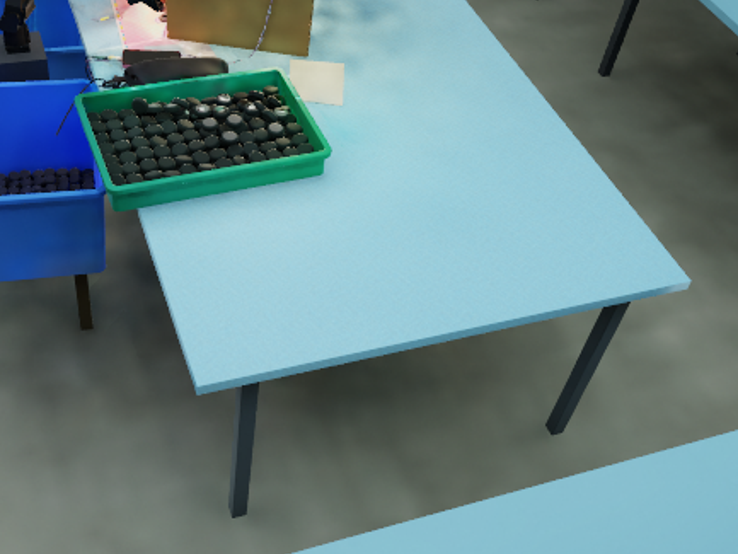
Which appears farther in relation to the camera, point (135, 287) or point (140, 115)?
point (135, 287)

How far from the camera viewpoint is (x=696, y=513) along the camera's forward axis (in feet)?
6.090

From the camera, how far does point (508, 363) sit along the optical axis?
2926mm

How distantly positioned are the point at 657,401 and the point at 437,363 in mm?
676

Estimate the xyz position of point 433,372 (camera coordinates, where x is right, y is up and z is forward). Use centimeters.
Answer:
(19.5, -28.8, 285.9)

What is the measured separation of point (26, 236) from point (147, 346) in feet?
1.917

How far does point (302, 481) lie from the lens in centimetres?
253.1

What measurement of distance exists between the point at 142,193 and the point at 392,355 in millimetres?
1015

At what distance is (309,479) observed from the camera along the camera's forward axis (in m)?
2.538

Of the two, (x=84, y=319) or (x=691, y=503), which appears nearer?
(x=691, y=503)

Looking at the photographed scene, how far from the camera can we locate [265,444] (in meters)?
2.595

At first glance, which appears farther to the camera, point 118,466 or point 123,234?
point 123,234

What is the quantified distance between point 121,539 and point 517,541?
1.082 meters

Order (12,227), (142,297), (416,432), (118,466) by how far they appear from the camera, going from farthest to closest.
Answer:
(142,297) > (416,432) > (118,466) > (12,227)

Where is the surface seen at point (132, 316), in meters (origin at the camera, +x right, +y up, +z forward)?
(-0.719, -0.119, 2.839)

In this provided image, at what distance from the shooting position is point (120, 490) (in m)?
2.431

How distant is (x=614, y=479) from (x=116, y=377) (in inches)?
57.00

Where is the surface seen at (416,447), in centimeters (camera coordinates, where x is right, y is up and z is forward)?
(13.4, -48.0, 266.2)

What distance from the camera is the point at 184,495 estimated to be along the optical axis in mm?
2450

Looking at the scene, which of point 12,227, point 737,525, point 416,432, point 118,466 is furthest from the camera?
point 416,432

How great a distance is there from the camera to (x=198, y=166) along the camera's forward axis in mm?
2325

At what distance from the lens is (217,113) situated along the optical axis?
2424 millimetres

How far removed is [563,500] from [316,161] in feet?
3.339
